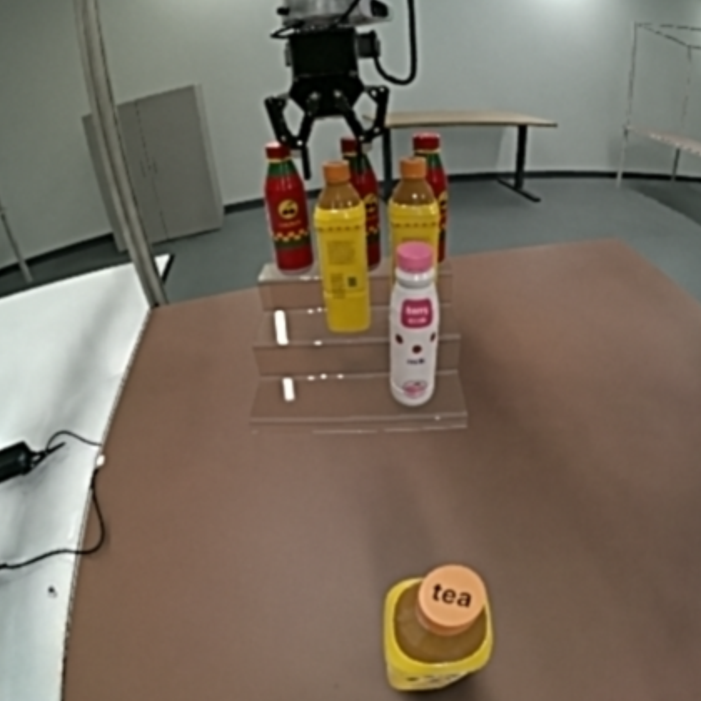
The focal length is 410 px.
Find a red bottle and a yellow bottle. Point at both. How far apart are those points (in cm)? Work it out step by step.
Red bottle: at (284, 192), depth ≈ 51.5 cm
Yellow bottle: at (353, 294), depth ≈ 52.6 cm
Offset in the image plane ≈ 16.3 cm
Depth offset = 52.6 − 51.5 = 1.1 cm
Distance = √(offset in the image plane² + depth offset²) = √(16.3² + 1.1²) = 16.3 cm
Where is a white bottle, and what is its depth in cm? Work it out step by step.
Pixel: (414, 366)
Opposite edges: (390, 336), (437, 336)
Span in pixels = 437 − 390 = 47 px
Actual span ≈ 5.3 cm
Depth = focal length × actual span / span in pixels = 410 × 5.3 / 47 = 46.2 cm
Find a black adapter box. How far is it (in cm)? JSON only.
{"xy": [9, 456], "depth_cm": 45.8}
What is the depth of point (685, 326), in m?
0.647
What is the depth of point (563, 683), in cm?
24.9
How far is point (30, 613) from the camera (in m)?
0.302
